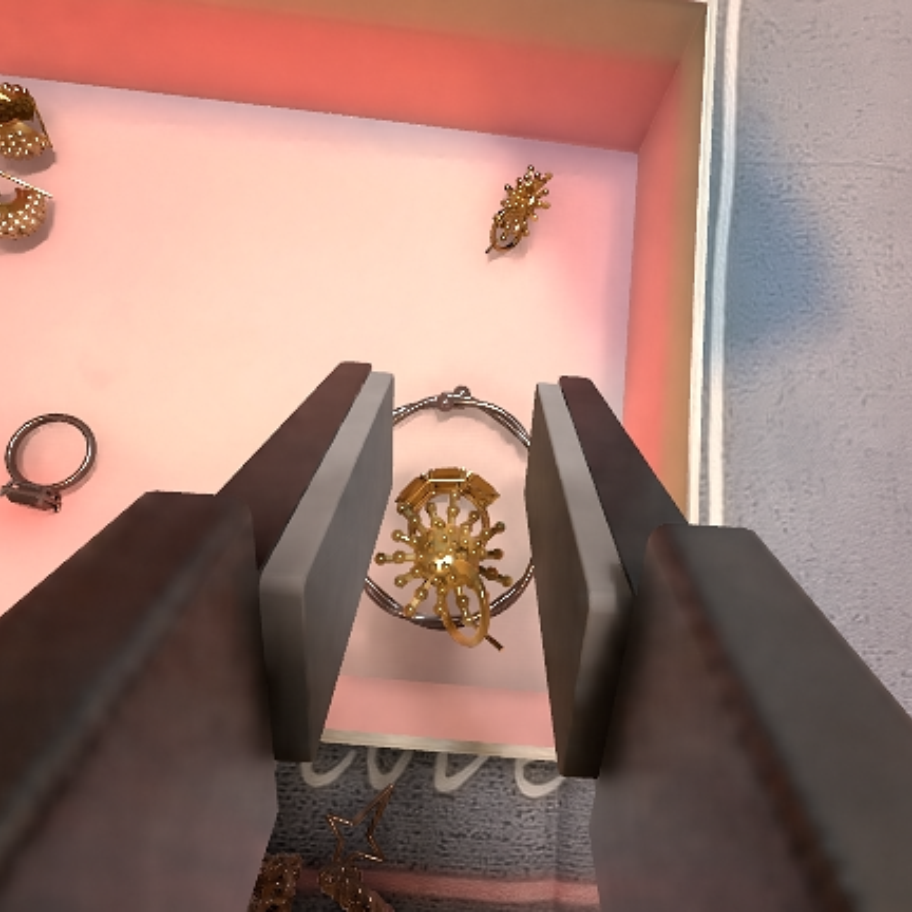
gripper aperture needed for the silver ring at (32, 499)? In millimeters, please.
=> around 19 mm
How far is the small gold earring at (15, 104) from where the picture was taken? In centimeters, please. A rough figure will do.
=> around 17 cm
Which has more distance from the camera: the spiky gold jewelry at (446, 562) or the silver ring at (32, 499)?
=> the silver ring
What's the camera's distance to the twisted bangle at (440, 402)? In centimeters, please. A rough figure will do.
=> around 16 cm
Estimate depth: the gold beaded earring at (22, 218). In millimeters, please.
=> around 157 mm
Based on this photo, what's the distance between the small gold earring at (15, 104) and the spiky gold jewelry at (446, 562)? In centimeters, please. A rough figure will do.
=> around 17 cm
